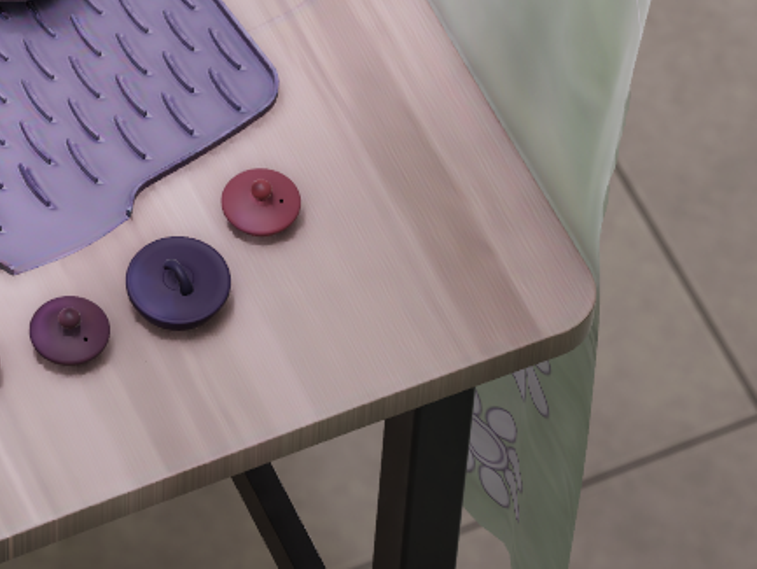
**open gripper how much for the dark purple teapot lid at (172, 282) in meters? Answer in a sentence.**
The dark purple teapot lid at (172, 282) has a width of 0.06 m.

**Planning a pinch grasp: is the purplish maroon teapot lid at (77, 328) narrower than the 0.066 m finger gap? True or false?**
true

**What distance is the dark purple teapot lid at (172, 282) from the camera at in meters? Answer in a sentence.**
The camera's distance to the dark purple teapot lid at (172, 282) comes out to 2.93 m.

